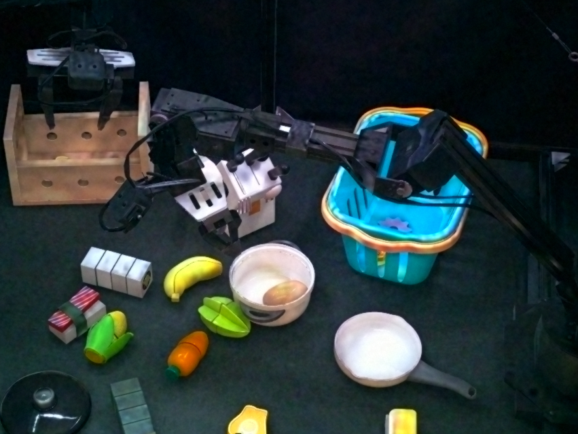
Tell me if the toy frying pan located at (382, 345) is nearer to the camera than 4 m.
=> Yep.
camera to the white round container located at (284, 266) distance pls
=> Roughly 1.90 m.
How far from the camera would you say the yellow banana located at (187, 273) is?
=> Roughly 1.87 m.
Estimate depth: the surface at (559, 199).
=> Roughly 2.04 m.
